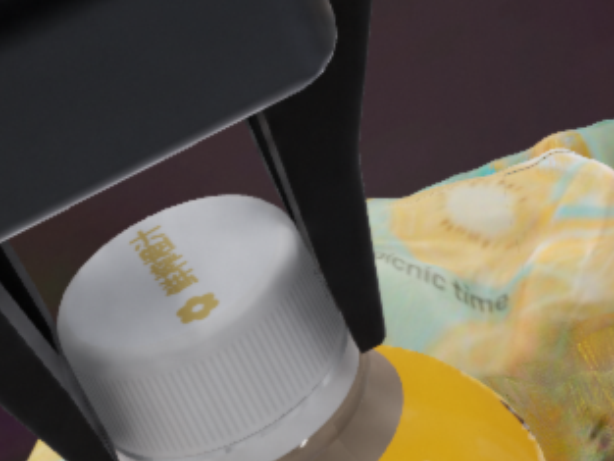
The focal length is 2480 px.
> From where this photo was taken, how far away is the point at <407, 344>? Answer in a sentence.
The point at <407, 344> is at a depth of 23.0 inches.
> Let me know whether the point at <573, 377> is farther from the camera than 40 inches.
No
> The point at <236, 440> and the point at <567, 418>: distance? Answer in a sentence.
The straight-line distance between the point at <236, 440> and the point at <567, 418> is 12.6 inches.
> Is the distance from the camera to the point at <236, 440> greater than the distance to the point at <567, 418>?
No
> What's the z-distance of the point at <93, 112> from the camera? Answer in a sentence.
From the viewpoint of this photo, the point at <93, 112> is 5.8 inches away.
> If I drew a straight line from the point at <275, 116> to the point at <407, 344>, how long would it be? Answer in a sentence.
The distance of the point at <275, 116> from the point at <407, 344> is about 13.6 inches.
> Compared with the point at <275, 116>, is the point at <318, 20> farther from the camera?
No
